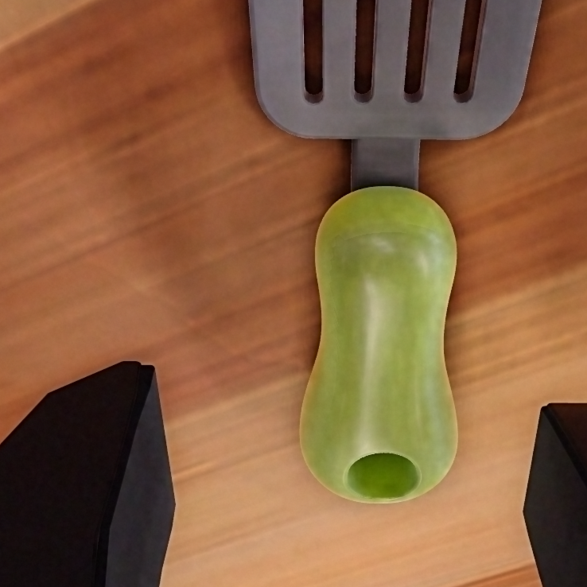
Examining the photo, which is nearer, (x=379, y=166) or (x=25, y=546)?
(x=25, y=546)

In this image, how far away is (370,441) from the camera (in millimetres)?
94

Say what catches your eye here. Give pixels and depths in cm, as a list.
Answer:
- spatula [394, 377]: 9.0 cm

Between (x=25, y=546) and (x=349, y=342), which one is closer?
(x=25, y=546)

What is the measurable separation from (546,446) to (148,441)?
0.05 metres

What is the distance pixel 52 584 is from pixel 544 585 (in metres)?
0.06

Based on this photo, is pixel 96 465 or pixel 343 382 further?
pixel 343 382

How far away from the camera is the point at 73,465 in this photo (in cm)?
7.0

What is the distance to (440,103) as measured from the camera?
8.8cm

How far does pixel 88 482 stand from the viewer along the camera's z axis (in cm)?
6.8

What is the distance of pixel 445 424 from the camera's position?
9.6 centimetres

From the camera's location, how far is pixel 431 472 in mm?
97

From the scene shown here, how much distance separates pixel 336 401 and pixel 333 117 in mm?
37

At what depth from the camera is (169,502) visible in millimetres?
91

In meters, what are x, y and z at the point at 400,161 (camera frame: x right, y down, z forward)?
(0.014, -0.017, 0.093)

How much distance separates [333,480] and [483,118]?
0.05 metres

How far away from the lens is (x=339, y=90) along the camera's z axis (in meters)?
0.09

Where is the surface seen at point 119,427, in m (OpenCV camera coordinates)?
(-0.018, 0.014, 0.075)
